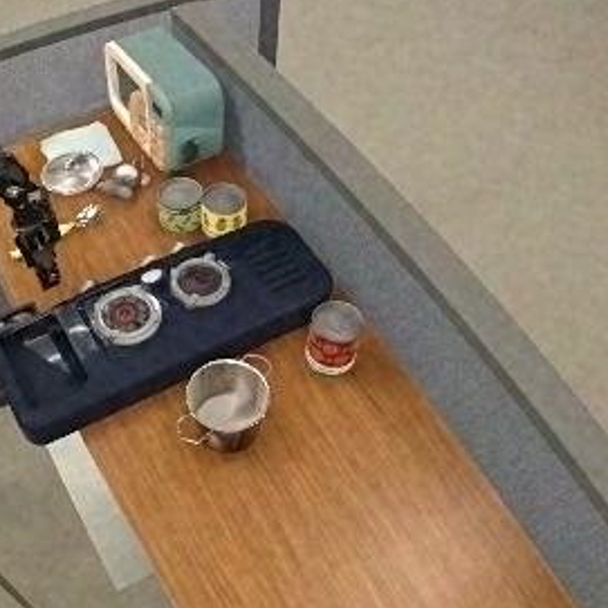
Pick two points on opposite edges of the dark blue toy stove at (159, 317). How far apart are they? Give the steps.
Physical size ≈ 43.4 cm
Edges: (2, 389), (311, 249)
Apparent size = √((311 − 2)² + (389 − 249)²) = 339 px
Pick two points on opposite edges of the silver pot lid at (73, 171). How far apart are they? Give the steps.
Physical size ≈ 9.9 cm
Edges: (40, 180), (102, 164)
Apparent size = √((102 − 40)² + (180 − 164)²) = 64 px
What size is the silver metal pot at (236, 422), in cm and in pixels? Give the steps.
Physical size ≈ 10.7 cm
Edges: (212, 450), (238, 361)
Apparent size = √((238 − 212)² + (450 − 361)²) = 93 px
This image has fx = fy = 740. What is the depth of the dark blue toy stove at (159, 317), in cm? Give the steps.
Depth = focal length × physical size / apparent size = 740 × 43.4 / 339 = 94.7 cm
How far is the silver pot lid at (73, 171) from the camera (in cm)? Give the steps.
Depth = focal length × physical size / apparent size = 740 × 9.9 / 64 = 114.5 cm
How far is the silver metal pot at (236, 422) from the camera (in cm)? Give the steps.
Depth = focal length × physical size / apparent size = 740 × 10.7 / 93 = 85.1 cm
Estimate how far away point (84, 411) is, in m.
0.840
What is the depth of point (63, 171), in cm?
107.5
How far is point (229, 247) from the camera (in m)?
0.955
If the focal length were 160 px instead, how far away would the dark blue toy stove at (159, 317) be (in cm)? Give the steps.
Depth = focal length × physical size / apparent size = 160 × 43.4 / 339 = 20.5 cm
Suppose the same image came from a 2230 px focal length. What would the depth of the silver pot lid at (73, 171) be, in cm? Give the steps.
Depth = focal length × physical size / apparent size = 2230 × 9.9 / 64 = 345.0 cm
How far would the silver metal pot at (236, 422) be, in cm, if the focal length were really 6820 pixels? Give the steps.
Depth = focal length × physical size / apparent size = 6820 × 10.7 / 93 = 784.7 cm
